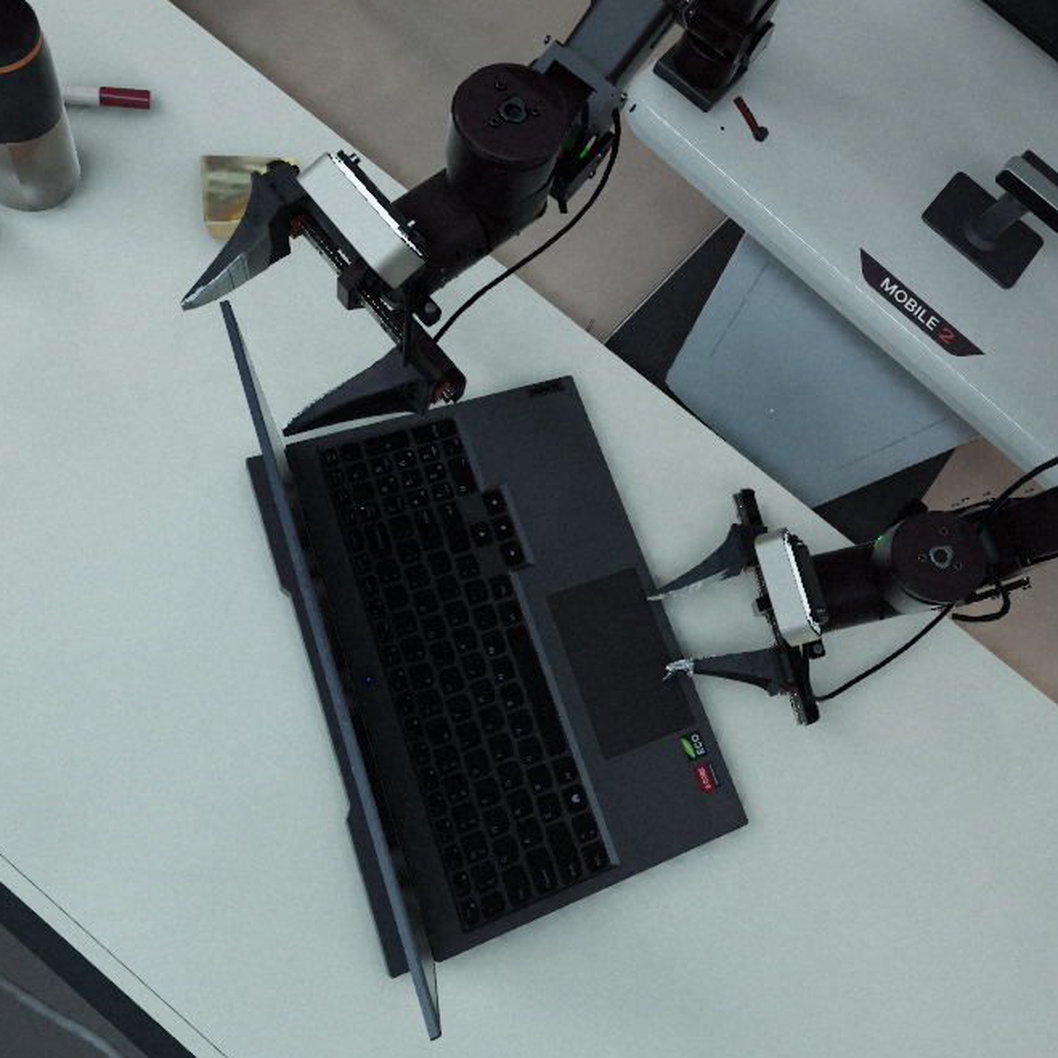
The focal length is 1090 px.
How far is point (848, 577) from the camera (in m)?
0.778
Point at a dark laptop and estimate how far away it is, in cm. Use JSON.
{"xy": [431, 667], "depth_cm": 74.9}
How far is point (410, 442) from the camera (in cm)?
81.5
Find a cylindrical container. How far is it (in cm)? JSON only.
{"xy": [18, 126], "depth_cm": 74.5}
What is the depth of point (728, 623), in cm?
83.8
